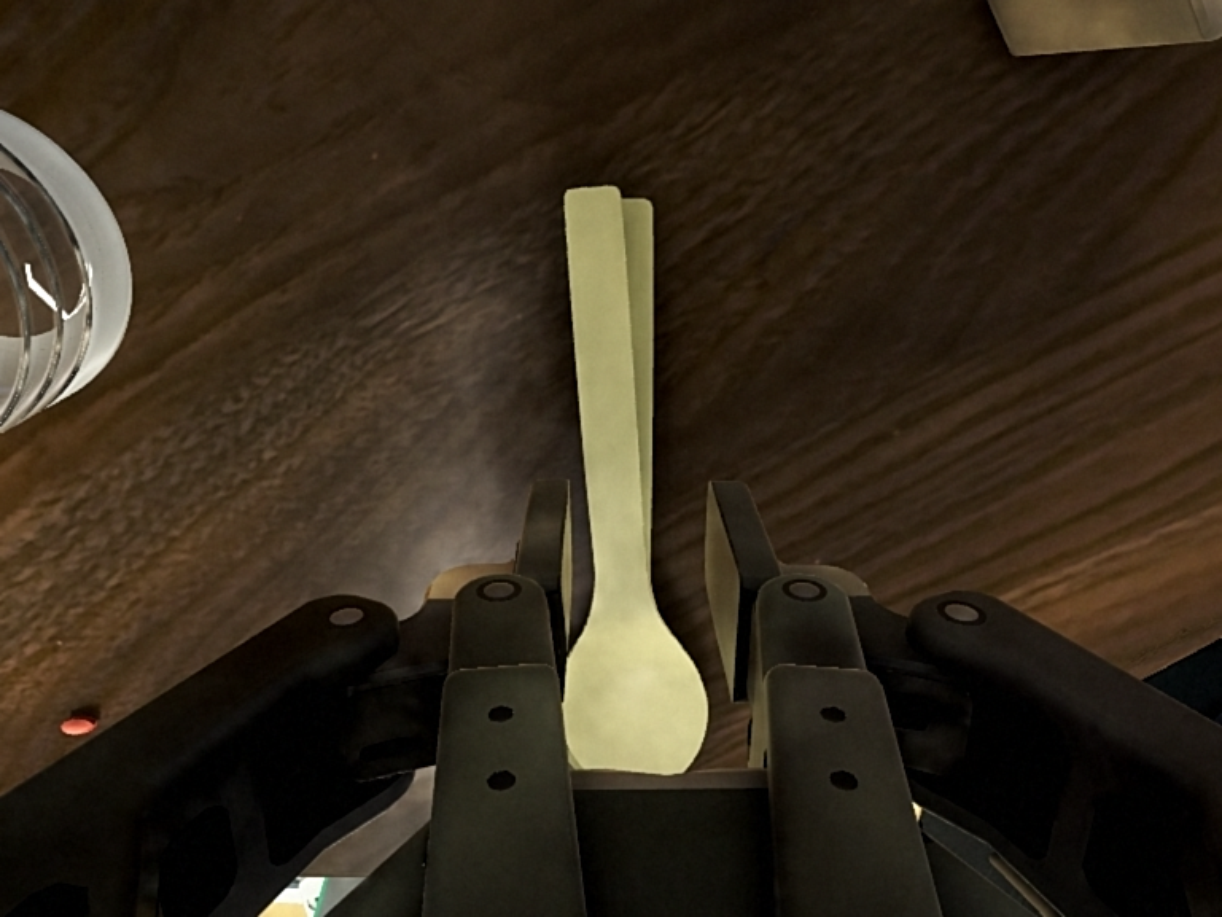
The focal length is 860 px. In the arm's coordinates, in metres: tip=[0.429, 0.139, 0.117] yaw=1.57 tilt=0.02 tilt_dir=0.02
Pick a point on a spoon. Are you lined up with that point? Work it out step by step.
Spoon: pixel (622, 667)
Where the gripper would land: (635, 458)
Gap right in the picture ≈ -0.002 m
Gap up in the picture ≈ -0.062 m
Picture right, in the arm's axes = (cos(yaw), sin(yaw)) = (cos(1.57), sin(1.57)) = (0.001, 1.000)
Picture up, in the arm's axes = (-sin(yaw), cos(yaw)) = (-1.000, 0.001)
Move = gap right * picture right + gap up * picture up = -0.002 * (0.001, 1.000) + (-0.062) * (-1.000, 0.001) = (0.062, -0.002) m
New position = tip + move = (0.429, 0.139) + (0.062, -0.002) = (0.491, 0.137) m
Distance to move = sqrt(0.062^2 + (-0.002)^2) = 0.062 m
Lined up (within 0.02 m)? 0.062 >= 0.02, so no
